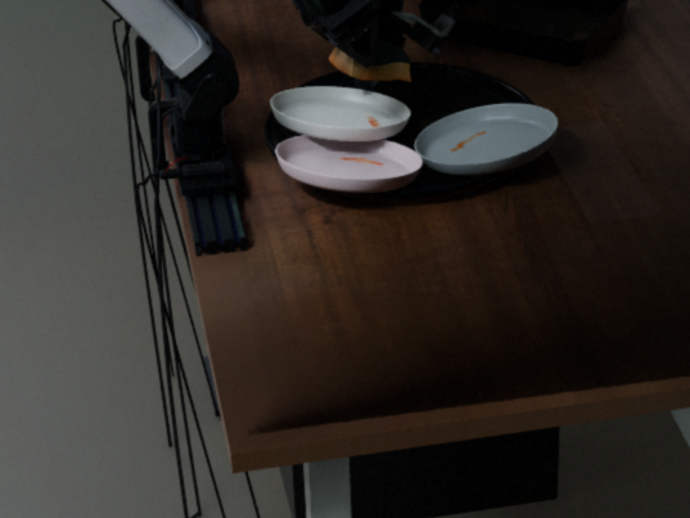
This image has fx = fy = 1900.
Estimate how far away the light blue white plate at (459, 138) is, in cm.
241.8
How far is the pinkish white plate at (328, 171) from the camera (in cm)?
247.5
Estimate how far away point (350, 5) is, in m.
2.329
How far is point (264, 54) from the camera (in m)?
2.716
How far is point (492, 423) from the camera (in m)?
1.972
